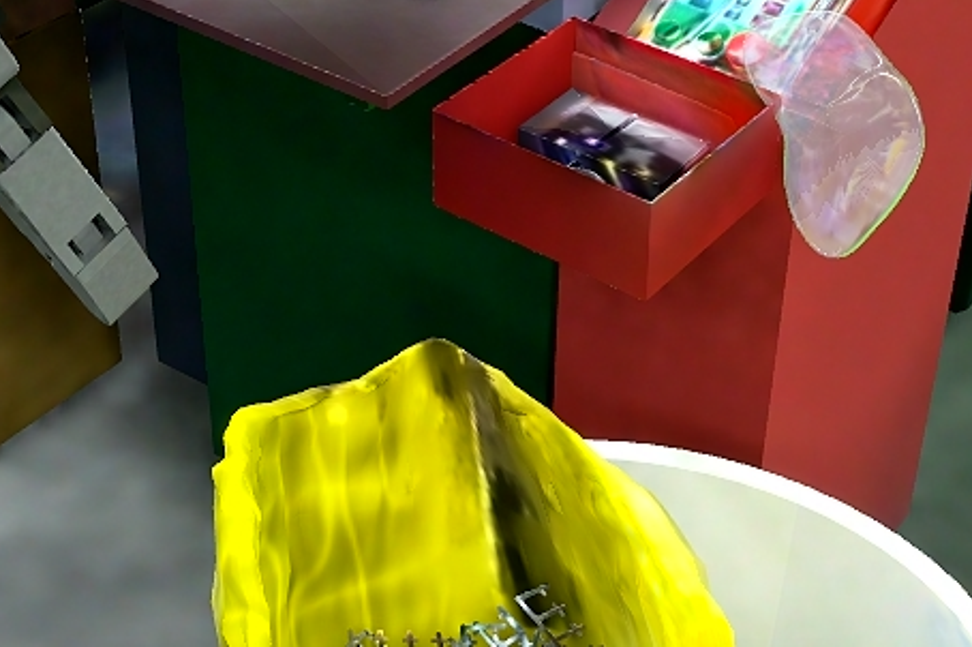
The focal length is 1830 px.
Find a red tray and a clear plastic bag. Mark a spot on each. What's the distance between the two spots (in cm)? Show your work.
Red tray: pixel (510, 196), depth ~ 137.0 cm
Clear plastic bag: pixel (844, 114), depth ~ 136.6 cm
Difference across the image ~ 25.6 cm
Depth difference = 137.0 - 136.6 = 0.4 cm
Straight-line distance = sqrt(difference across the image**2 + depth difference**2) = sqrt(25.6**2 + 0.4**2) = 25.6 cm
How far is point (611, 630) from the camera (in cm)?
134.5
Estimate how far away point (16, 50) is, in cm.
193.0
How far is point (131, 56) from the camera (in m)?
2.011
